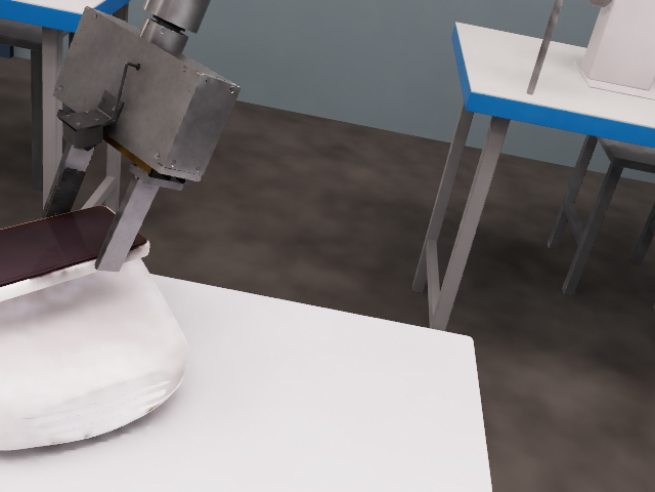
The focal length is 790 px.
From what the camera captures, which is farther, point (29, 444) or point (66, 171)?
point (66, 171)

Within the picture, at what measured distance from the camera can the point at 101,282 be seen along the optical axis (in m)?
0.725

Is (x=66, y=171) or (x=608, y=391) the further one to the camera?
(x=608, y=391)

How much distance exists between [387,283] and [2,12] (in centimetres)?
125.8

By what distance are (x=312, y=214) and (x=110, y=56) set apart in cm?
195.5

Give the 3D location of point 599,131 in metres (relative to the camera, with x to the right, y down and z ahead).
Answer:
(0.523, -0.220, 1.526)

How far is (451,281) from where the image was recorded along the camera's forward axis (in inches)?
69.20

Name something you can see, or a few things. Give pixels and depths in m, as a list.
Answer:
- smartphone (74,241): 0.673 m

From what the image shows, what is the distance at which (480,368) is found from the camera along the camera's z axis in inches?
80.14

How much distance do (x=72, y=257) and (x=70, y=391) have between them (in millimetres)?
112

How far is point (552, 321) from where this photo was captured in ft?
7.521

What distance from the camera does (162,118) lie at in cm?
60.6

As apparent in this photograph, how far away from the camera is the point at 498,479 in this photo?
1.705m

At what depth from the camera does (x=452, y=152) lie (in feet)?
6.815

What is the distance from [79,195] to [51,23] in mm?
994

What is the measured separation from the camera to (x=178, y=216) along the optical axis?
95.79 inches

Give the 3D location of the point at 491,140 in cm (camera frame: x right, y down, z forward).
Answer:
(33.0, -21.1, 159.0)

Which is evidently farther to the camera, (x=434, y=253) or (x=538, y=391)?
(x=434, y=253)
